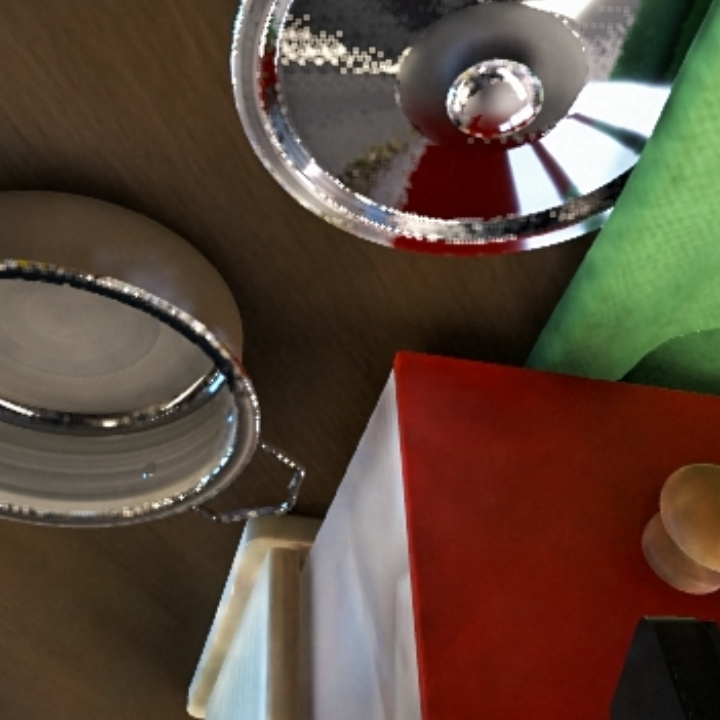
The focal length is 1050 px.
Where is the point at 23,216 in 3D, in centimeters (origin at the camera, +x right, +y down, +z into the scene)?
(-7.0, -3.0, 21.1)

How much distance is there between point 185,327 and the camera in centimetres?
21.1

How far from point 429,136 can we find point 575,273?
58 mm

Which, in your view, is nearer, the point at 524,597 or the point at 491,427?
the point at 524,597

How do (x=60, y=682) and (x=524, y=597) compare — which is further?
(x=60, y=682)

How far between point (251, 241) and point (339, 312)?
0.105 ft

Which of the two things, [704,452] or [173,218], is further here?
[704,452]

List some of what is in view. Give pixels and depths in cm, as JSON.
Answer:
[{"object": "silver pot", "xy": [95, 386], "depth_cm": 27.6}]

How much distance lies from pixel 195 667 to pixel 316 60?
0.29m

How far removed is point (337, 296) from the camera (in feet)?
0.82

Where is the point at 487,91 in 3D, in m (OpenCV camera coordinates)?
(0.023, -0.049, 0.190)

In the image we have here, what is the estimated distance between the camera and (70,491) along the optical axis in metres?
0.27

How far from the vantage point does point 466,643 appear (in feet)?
0.68

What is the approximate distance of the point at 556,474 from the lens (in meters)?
0.24

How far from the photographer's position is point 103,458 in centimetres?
28.0

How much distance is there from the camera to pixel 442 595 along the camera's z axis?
21.2 centimetres

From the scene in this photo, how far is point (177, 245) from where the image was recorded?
0.23m

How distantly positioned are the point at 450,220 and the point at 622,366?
59mm
